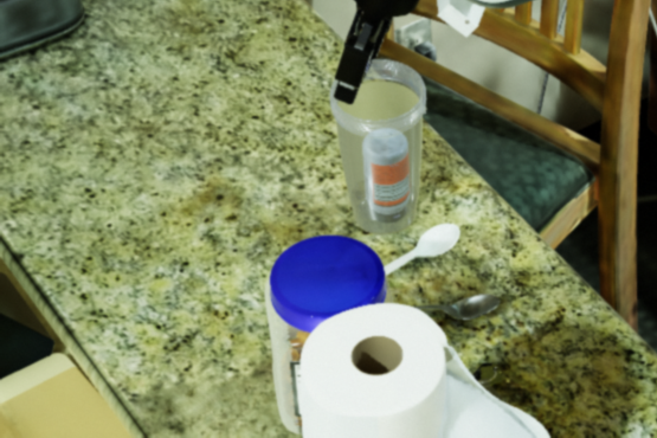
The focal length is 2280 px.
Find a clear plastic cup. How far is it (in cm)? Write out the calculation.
Location: (386, 142)
Endpoints: (378, 59), (378, 234)
Span in pixels = 234 - 59 = 175 px
Real span ≈ 19.8 cm
Distance from the camera = focal length · real span / span in pixels = 2280 · 19.8 / 175 = 258.0 cm
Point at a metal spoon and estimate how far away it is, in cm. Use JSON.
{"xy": [471, 311], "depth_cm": 242.0}
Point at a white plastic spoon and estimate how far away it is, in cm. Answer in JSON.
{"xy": [440, 242], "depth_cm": 249.9}
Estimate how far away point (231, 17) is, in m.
2.815
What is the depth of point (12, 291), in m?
2.559
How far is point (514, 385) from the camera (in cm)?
234.4
